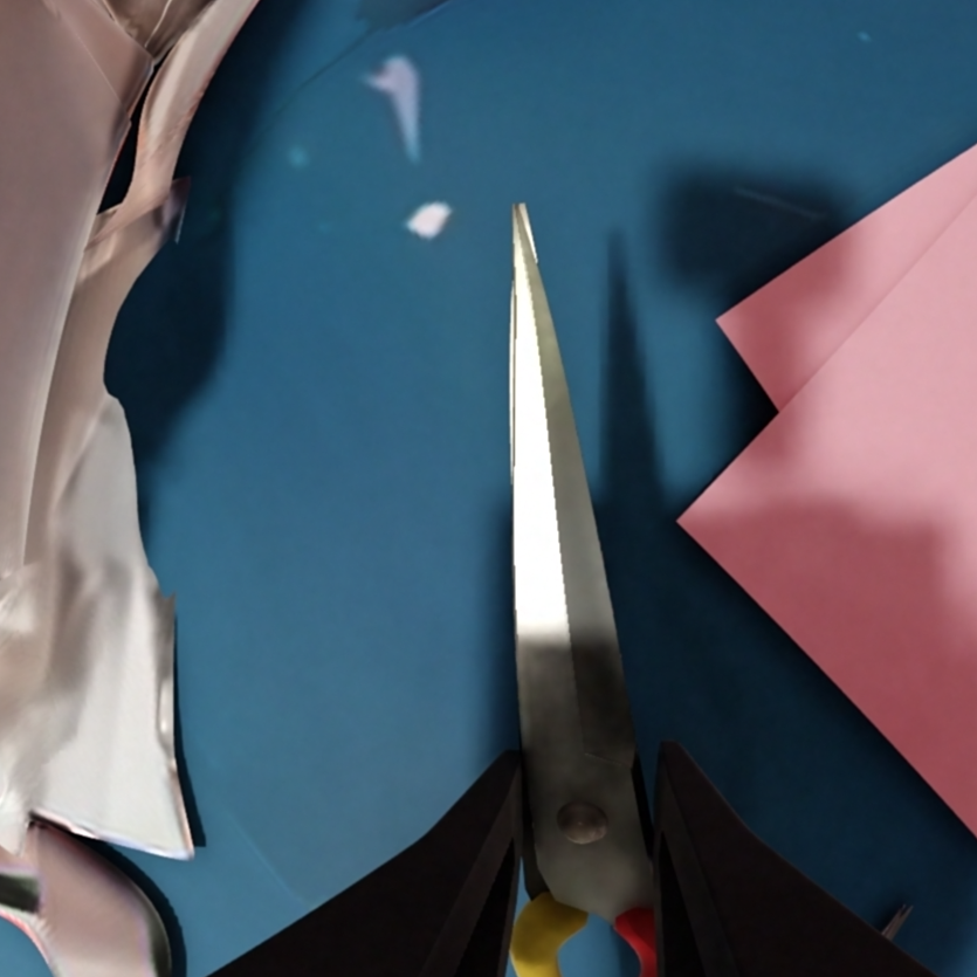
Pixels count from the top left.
<question>How far in front of the tool tip does the pink sheet at pixel <792, 330> sit along the approach axis, ignoring sideways offset?</question>
<answer>around 68 millimetres</answer>
<question>Is the arm lined up on the pink sheet at pixel <792, 330>, give or take 42 millimetres?</question>
<answer>no</answer>
<question>What is the full left/right, up/down, forward/back move of the jaws toward pixel <604, 547>?</question>
<answer>right 1 millimetre / up 15 millimetres / forward 56 millimetres</answer>
